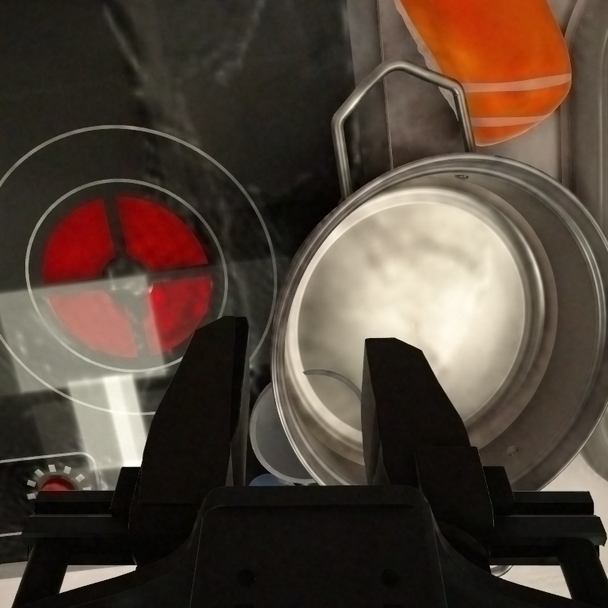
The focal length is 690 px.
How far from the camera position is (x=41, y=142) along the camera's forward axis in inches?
7.73

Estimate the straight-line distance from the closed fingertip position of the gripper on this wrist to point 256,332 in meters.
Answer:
0.06

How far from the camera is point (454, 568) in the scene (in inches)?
3.64

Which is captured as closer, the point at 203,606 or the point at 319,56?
the point at 203,606

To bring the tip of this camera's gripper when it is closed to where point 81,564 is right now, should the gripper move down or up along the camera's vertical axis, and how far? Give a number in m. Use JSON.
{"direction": "down", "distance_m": 0.031}

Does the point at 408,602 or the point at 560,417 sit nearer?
the point at 408,602

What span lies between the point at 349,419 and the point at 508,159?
8.8 cm

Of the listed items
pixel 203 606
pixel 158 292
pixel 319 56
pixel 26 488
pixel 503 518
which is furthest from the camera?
pixel 26 488

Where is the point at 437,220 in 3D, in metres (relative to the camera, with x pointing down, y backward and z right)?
(-0.024, -0.201, 0.039)

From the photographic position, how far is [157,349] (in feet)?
0.71

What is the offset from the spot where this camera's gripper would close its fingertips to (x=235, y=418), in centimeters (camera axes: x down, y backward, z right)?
(0.6, 3.3, -1.4)

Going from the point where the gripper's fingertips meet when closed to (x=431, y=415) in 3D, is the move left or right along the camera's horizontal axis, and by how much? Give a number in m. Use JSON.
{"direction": "right", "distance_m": 0.023}

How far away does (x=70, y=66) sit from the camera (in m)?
0.19

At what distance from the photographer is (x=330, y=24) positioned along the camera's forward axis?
18.6 centimetres

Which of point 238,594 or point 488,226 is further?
point 488,226

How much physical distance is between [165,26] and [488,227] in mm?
108

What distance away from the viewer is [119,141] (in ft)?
0.64

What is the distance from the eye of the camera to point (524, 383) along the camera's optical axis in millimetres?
217

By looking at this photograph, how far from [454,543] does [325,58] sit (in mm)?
135

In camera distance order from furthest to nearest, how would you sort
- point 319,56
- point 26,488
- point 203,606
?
1. point 26,488
2. point 319,56
3. point 203,606

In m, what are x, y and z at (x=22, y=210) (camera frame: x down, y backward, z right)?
(-0.027, -0.203, -0.083)

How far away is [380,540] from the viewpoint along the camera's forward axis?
0.267 ft

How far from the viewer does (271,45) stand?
188mm

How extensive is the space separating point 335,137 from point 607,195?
0.09 m

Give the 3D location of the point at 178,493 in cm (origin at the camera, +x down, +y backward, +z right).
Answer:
(3.1, -11.3, -2.1)

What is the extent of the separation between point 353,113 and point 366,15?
0.03m
